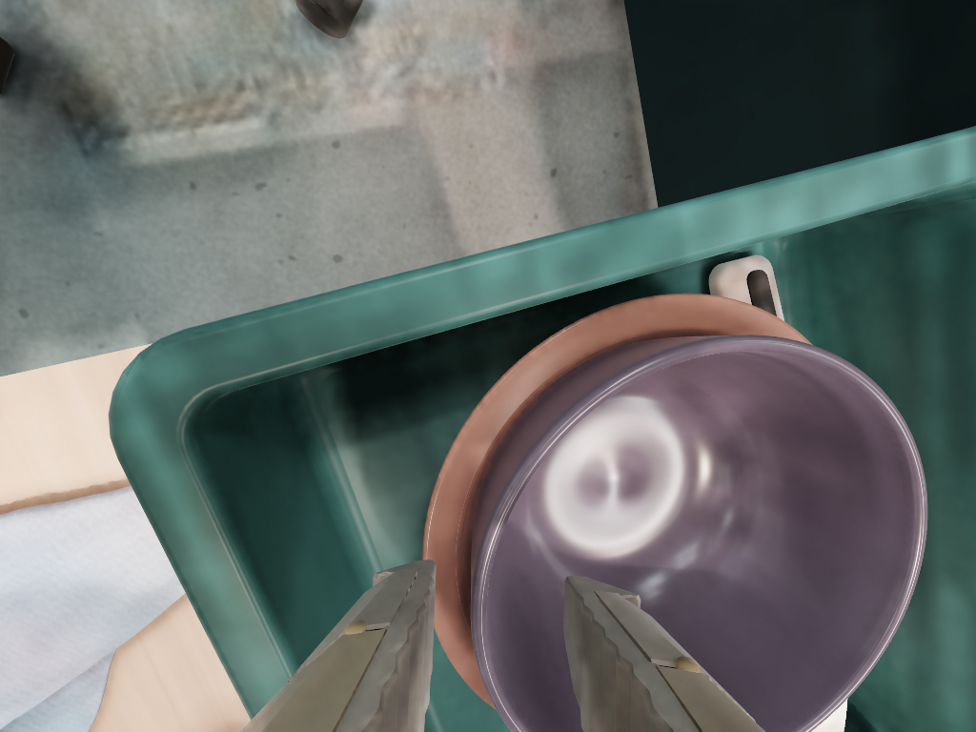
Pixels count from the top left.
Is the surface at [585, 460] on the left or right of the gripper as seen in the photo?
right
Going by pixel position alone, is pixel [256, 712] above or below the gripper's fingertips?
Below
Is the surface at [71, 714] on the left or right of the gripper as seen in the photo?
left
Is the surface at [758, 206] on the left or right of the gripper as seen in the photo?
right
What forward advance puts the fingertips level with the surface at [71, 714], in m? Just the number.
0.048
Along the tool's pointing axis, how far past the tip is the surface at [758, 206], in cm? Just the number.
2.2
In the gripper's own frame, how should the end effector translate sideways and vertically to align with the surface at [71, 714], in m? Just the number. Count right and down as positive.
-0.169, 0.080
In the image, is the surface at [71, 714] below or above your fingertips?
Below
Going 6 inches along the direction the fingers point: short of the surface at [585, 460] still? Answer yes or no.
No
